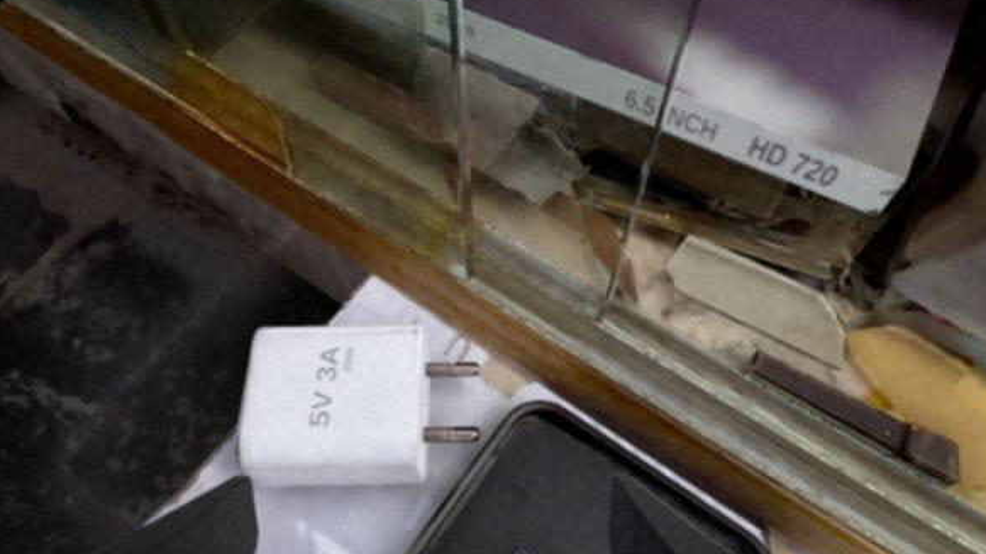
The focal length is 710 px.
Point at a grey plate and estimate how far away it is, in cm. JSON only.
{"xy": [715, 266], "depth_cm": 21.0}
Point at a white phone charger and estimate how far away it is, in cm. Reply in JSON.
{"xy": [375, 405], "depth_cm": 18.2}
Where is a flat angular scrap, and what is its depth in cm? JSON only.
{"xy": [776, 241], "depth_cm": 20.1}
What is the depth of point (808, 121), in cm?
16.7
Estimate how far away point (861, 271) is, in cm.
19.9
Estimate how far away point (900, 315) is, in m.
0.190
